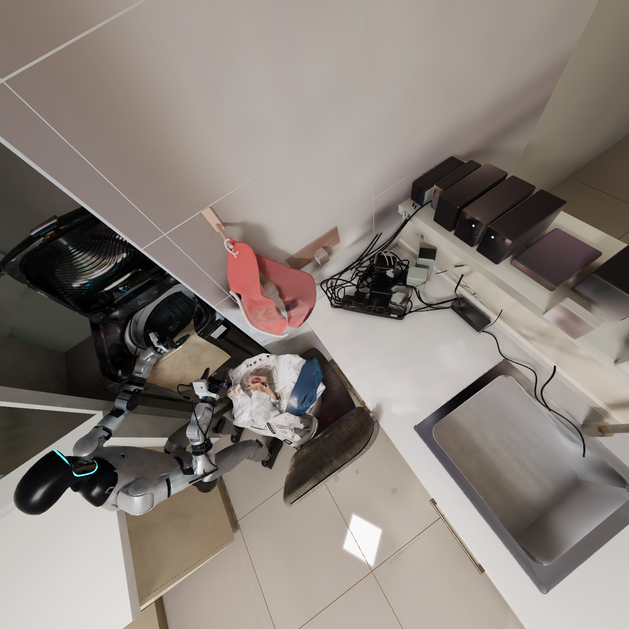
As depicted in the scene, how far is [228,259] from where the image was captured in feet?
2.23

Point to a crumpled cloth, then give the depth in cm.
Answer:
(259, 363), 114.9 cm

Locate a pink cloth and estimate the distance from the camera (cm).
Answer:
(259, 305), 85.6 cm

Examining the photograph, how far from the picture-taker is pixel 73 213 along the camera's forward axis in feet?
3.41

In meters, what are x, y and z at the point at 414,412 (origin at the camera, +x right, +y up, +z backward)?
(0.355, -0.348, -0.911)

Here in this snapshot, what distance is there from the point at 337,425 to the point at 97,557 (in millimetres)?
1007

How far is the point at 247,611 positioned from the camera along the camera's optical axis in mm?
1417

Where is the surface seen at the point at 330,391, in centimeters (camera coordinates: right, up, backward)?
(8.9, -42.0, -138.4)

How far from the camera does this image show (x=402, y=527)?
1.42m

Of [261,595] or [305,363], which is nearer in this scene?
[305,363]

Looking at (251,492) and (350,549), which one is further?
(251,492)

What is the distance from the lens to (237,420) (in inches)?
45.18

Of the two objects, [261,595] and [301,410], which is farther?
[261,595]

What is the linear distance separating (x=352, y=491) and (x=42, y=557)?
1.40 metres

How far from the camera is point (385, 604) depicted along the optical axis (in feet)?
4.28

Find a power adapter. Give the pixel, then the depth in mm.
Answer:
[424, 264], 1014 mm

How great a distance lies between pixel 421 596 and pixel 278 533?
803mm

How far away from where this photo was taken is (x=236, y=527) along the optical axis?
5.219ft

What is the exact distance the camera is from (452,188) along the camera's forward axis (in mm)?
839

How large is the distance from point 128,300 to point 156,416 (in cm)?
65.2
